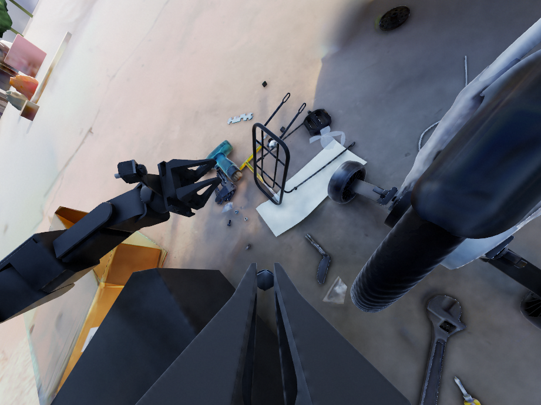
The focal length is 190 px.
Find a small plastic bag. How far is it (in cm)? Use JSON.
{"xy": [339, 294], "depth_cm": 45.7}
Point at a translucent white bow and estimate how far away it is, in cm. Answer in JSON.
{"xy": [328, 139], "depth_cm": 55.5}
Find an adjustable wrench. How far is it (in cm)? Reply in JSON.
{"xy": [439, 312], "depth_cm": 36.9}
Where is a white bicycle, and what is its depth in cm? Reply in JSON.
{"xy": [461, 199], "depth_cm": 11.7}
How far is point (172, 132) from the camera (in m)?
1.011
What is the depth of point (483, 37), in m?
0.448
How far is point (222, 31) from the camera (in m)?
1.018
